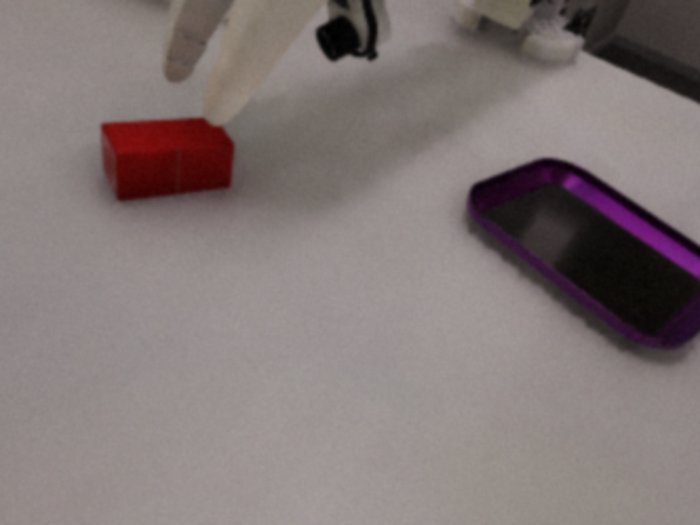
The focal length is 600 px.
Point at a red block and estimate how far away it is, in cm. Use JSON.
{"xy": [125, 148], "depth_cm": 19.8}
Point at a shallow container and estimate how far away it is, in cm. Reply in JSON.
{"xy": [591, 256], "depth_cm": 26.0}
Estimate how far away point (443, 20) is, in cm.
47.0
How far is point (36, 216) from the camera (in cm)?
19.2
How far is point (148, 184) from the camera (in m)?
0.209
